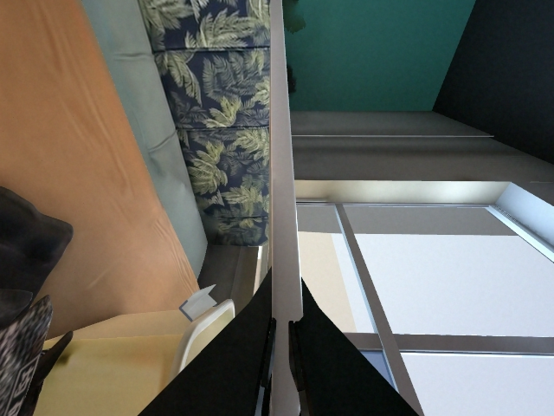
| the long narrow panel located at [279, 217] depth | 69 mm |
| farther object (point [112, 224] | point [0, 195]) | Point [112, 224] |
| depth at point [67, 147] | 221 mm |
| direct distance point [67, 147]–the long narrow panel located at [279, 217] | 274 mm |
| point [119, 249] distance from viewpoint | 293 mm |
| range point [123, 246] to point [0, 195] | 160 mm |
